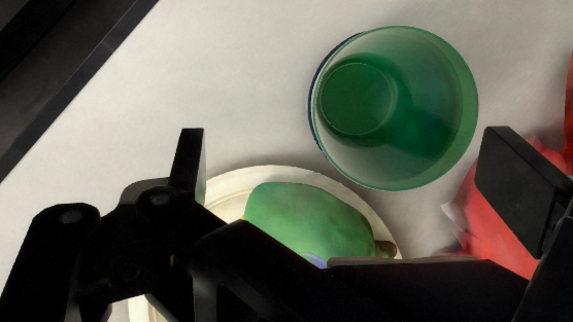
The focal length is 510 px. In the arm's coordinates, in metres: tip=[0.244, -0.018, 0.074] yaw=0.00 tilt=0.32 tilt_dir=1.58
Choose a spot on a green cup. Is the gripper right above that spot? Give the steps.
Green cup: pixel (418, 117)
Going straight down, the gripper lands at: (287, 105)
Error right in the image ≈ 0.070 m
Error up in the image ≈ -0.004 m
Image right, in the arm's axes = (cos(yaw), sin(yaw)) = (cos(0.00), sin(0.00)) = (1.000, 0.000)
Image up, in the arm's axes = (-sin(yaw), cos(yaw)) = (0.000, 1.000)
Move = error right × image right + error up × image up = 0.070 × (1.000, 0.000) + (-0.004) × (0.000, 1.000) = (0.070, -0.004) m
Goal = tip + move = (0.244, -0.018) + (0.070, -0.004) = (0.314, -0.022) m
Length of the move = √(0.070² + (-0.004)²) = 0.070 m
Lined up (within 0.02 m)? 0.070 ≥ 0.02, so no
